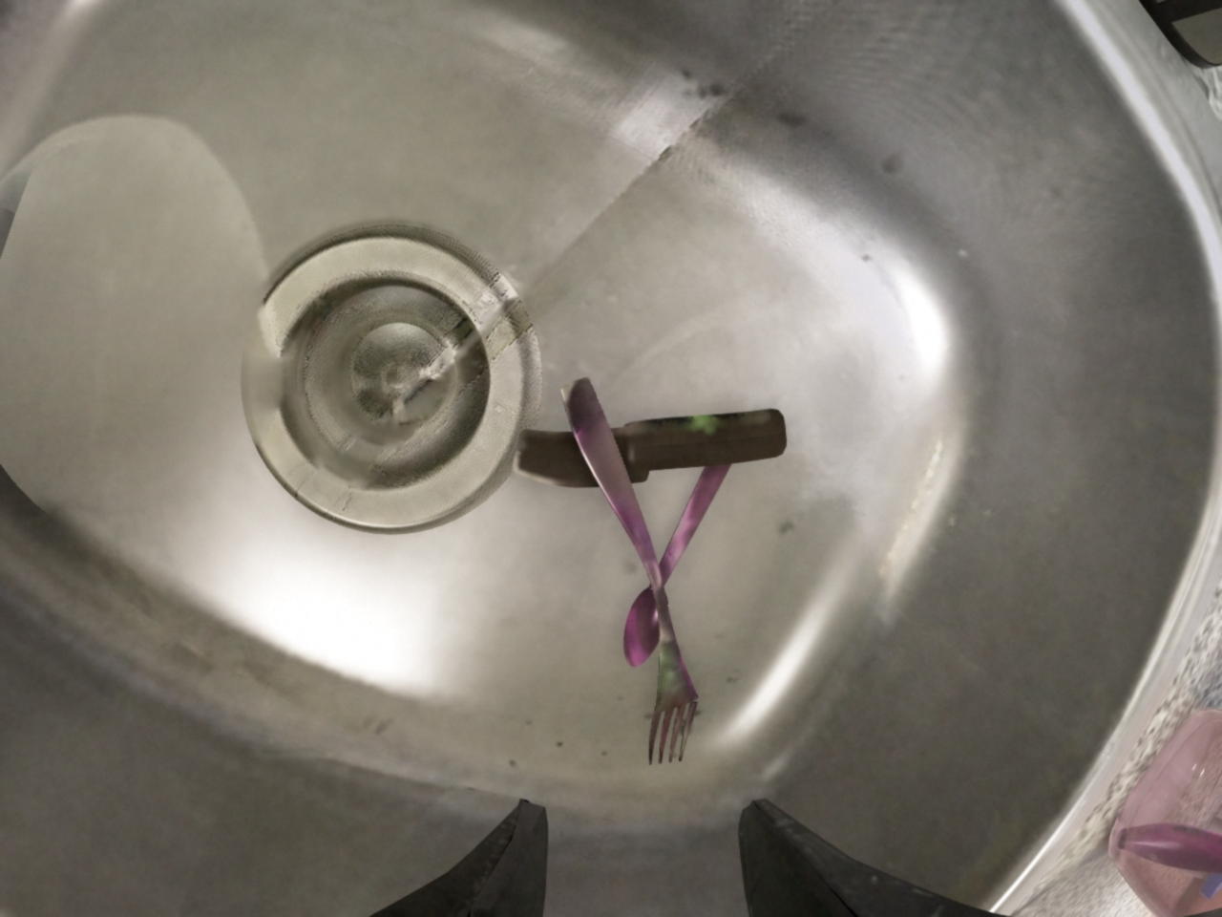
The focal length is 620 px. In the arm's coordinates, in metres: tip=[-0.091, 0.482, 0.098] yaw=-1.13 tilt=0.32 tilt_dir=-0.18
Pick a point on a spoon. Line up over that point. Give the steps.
Spoon: pixel (703, 487)
Where the gripper would land: (551, 539)
Offset right in the image ≈ 0.064 m
Offset up in the image ≈ 0.021 m
Image right, in the arm's axes = (cos(yaw), sin(yaw)) = (cos(-1.13), sin(-1.13)) = (0.427, -0.904)
Image up, in the arm's axes = (-sin(yaw), cos(yaw)) = (0.904, 0.427)
Move = offset right · image right + offset up · image up = 0.064 · (0.427, -0.904) + 0.021 · (0.904, 0.427) = (0.046, -0.049) m
New position = tip + move = (-0.091, 0.482) + (0.046, -0.049) = (-0.045, 0.433) m
Distance to move = √(0.046² + (-0.049)²) = 0.067 m
Lined up to begin with (within 0.02 m)? 0.067 ≥ 0.02, so no
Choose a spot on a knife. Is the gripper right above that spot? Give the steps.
Knife: pixel (687, 443)
Where the gripper would land: (551, 539)
Offset right in the image ≈ 0.054 m
Offset up in the image ≈ 0.042 m
Image right, in the arm's axes = (cos(yaw), sin(yaw)) = (cos(-1.13), sin(-1.13)) = (0.427, -0.904)
Image up, in the arm's axes = (-sin(yaw), cos(yaw)) = (0.904, 0.427)
Move = offset right · image right + offset up · image up = 0.054 · (0.427, -0.904) + 0.042 · (0.904, 0.427) = (0.061, -0.031) m
New position = tip + move = (-0.091, 0.482) + (0.061, -0.031) = (-0.030, 0.451) m
Distance to move = √(0.061² + (-0.031)²) = 0.068 m
Lined up (within 0.02 m)? 0.068 ≥ 0.02, so no
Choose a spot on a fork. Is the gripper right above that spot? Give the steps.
Fork: pixel (594, 428)
Where the gripper would land: (551, 539)
Offset right in the image ≈ 0.015 m
Offset up in the image ≈ 0.049 m
Image right, in the arm's axes = (cos(yaw), sin(yaw)) = (cos(-1.13), sin(-1.13)) = (0.427, -0.904)
Image up, in the arm's axes = (-sin(yaw), cos(yaw)) = (0.904, 0.427)
Move = offset right · image right + offset up · image up = 0.015 · (0.427, -0.904) + 0.049 · (0.904, 0.427) = (0.051, 0.007) m
New position = tip + move = (-0.091, 0.482) + (0.051, 0.007) = (-0.040, 0.489) m
Distance to move = √(0.051² + 0.007²) = 0.051 m
Lined up (within 0.02 m)? 0.051 ≥ 0.02, so no
